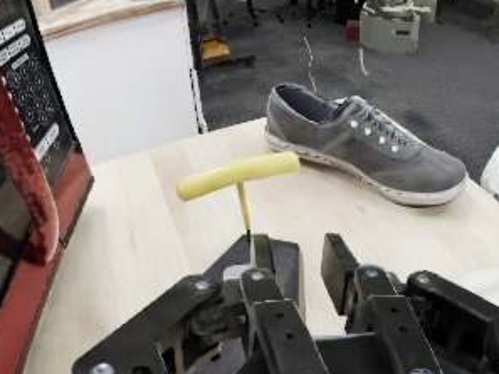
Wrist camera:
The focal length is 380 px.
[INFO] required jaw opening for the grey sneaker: 3.1 inches.
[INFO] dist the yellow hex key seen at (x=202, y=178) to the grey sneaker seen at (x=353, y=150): 7.6 inches.
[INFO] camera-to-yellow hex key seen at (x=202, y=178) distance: 8.8 inches.
